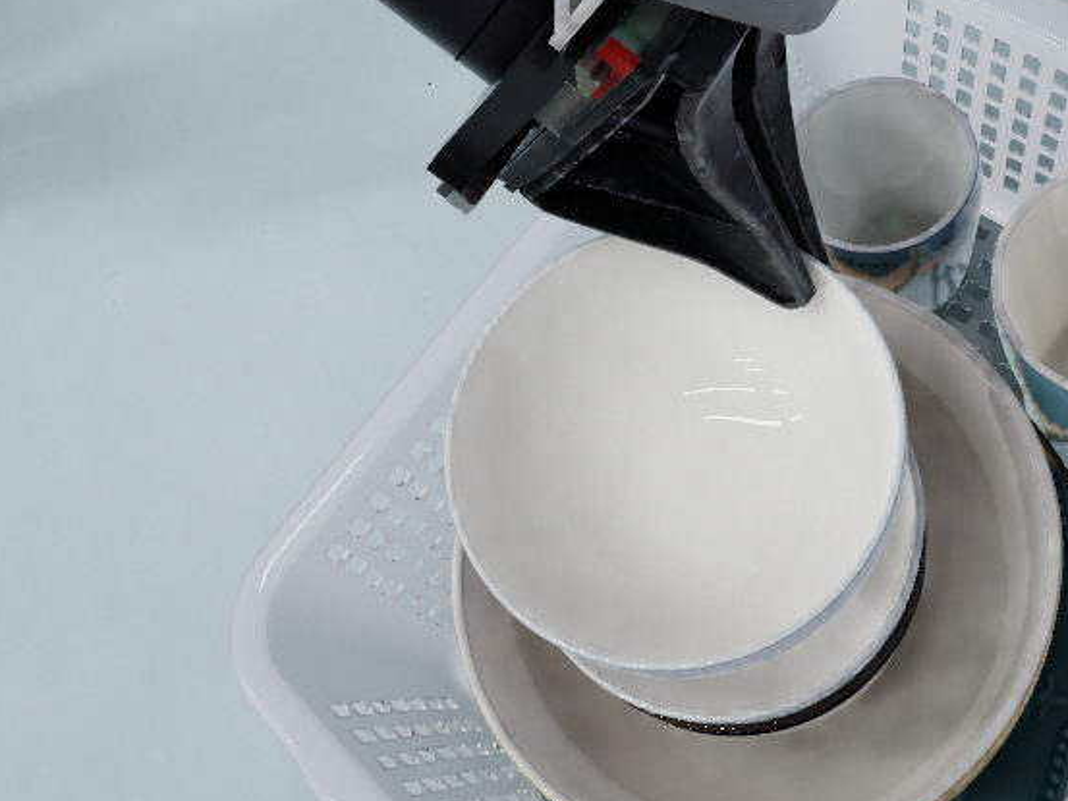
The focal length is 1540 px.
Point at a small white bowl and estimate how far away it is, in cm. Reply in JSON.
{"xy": [661, 487], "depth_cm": 44.1}
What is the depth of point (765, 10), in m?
0.271
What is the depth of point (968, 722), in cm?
46.6
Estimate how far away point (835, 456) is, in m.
0.424
